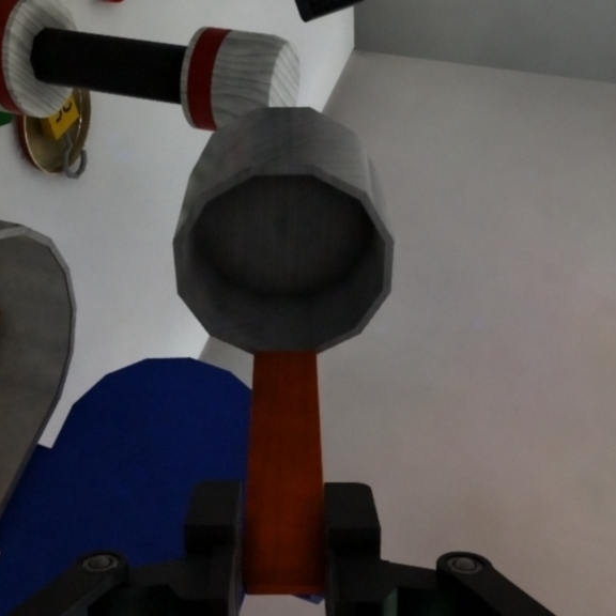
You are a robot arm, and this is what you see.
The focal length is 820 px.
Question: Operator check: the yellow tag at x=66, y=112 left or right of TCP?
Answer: Left

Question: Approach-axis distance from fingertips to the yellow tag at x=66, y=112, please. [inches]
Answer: Approximately 13.7 in

